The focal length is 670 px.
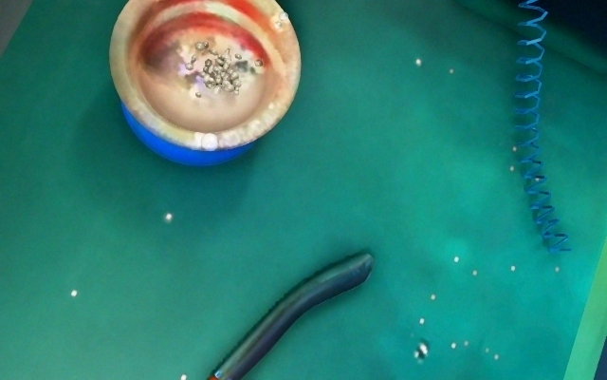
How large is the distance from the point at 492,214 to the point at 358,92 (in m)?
0.102

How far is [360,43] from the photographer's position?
1.241 ft

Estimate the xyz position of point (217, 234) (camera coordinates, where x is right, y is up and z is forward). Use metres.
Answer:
(-0.044, -0.023, 0.346)

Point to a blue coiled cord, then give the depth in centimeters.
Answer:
(528, 43), 33.7 centimeters

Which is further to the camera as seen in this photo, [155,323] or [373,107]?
[373,107]

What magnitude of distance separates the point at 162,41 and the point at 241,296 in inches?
5.31

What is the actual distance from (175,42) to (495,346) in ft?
0.771

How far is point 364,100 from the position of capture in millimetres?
374

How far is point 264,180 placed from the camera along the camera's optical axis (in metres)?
0.355

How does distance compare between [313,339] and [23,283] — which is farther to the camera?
[313,339]

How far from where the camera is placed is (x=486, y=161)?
0.383 meters

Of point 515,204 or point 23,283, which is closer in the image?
point 23,283

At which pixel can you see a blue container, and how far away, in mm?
(241, 60), 340 mm

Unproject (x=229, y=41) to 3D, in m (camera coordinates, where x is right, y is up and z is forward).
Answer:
(-0.037, 0.075, 0.340)

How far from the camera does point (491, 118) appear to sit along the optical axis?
15.27 inches

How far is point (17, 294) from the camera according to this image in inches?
12.71

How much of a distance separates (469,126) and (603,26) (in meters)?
0.088

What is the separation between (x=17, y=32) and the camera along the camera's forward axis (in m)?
0.341

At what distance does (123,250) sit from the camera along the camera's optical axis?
336 millimetres
